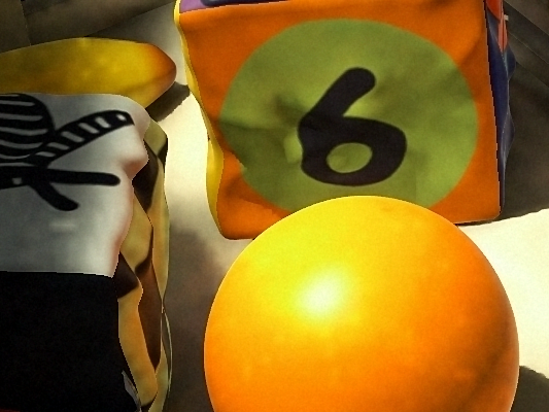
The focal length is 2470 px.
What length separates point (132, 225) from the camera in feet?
1.843

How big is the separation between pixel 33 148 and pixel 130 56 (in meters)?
0.135

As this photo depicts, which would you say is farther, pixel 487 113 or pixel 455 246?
pixel 487 113

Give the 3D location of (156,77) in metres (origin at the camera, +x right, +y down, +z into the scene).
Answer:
(-0.034, -0.037, 0.712)

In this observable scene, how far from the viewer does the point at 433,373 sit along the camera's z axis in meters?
0.535

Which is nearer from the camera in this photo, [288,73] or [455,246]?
[455,246]

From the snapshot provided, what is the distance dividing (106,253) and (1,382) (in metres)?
0.038

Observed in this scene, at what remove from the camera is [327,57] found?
2.052ft

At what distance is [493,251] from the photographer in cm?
64.9

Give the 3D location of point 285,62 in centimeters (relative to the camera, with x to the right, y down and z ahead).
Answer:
(0.3, -3.6, 62.7)

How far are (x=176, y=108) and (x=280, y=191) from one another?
75mm

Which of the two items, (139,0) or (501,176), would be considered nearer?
(501,176)

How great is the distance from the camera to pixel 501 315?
0.551 m

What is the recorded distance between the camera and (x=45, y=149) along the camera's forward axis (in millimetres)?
576

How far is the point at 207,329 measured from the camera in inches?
22.16

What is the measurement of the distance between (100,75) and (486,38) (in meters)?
0.127

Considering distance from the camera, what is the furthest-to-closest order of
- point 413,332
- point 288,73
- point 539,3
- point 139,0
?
point 139,0 → point 539,3 → point 288,73 → point 413,332

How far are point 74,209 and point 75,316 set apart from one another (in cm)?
2.8

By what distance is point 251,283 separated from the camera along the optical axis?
0.549 meters

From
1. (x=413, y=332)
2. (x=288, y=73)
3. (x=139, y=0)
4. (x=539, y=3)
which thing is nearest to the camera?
(x=413, y=332)

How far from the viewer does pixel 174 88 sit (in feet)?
2.394

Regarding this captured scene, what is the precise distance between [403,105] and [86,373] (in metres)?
0.128

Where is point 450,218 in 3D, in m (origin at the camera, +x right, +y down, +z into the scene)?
(0.047, 0.003, 0.658)
